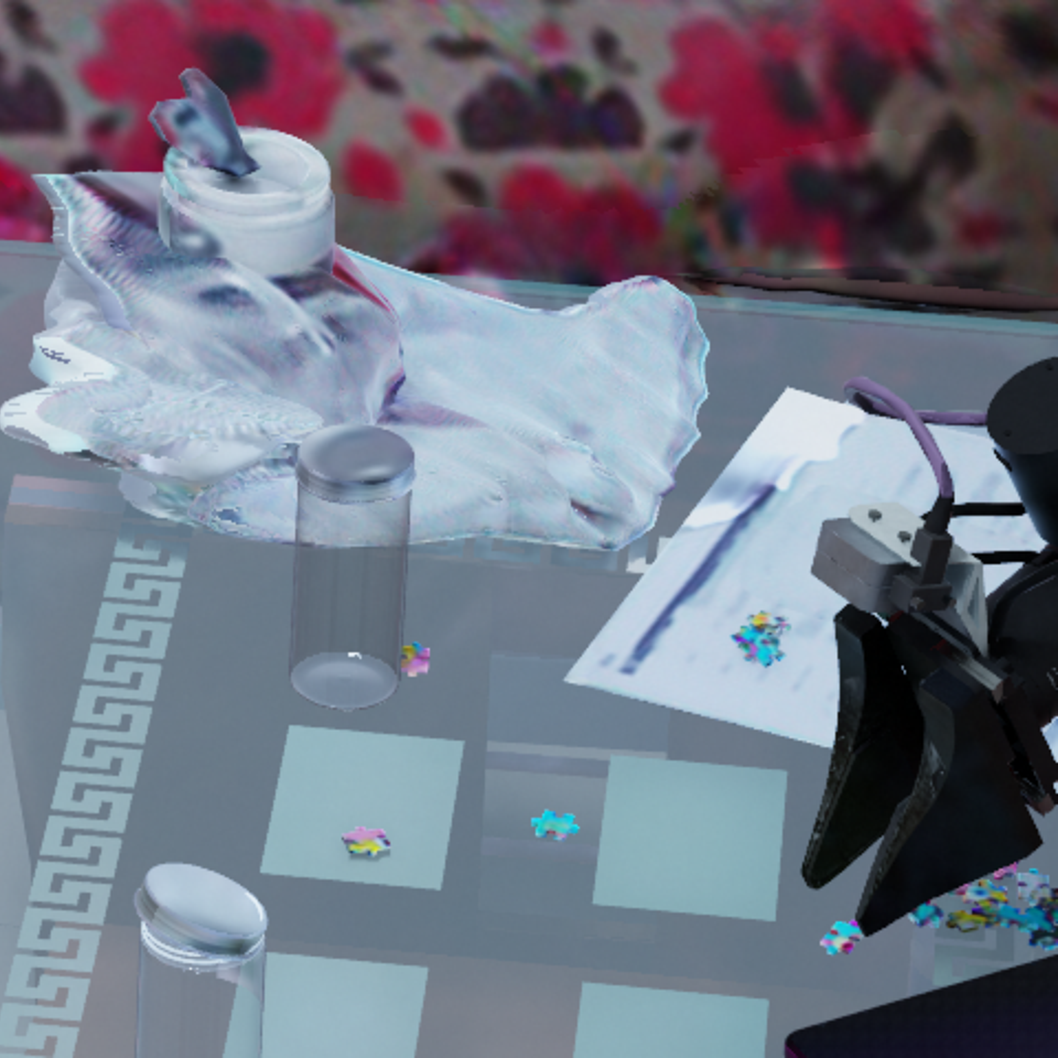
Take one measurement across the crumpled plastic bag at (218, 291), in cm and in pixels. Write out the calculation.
Actual size ≈ 18.7 cm
Edges: (53, 224), (405, 368)
Size in the image = √((405 − 53)² + (368 − 224)²) = 380 px
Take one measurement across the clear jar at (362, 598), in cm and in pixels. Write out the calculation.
Actual size ≈ 5.0 cm
Edges: (293, 594), (405, 601)
Size in the image = √((405 − 293)² + (601 − 594)²) = 112 px
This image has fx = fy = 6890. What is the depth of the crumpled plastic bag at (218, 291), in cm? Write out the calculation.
Distance from the camera = focal length × actual size / size in the image = 6890 × 18.7 / 380 = 339.1 cm
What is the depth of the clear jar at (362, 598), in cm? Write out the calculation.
Distance from the camera = focal length × actual size / size in the image = 6890 × 5.0 / 112 = 307.6 cm
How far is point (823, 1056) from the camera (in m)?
2.878
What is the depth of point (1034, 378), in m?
2.837
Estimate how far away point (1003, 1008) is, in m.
2.913
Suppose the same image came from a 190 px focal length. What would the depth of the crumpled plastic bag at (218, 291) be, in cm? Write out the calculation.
Distance from the camera = focal length × actual size / size in the image = 190 × 18.7 / 380 = 9.3 cm
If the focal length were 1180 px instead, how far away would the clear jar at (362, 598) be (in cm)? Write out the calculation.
Distance from the camera = focal length × actual size / size in the image = 1180 × 5.0 / 112 = 52.7 cm
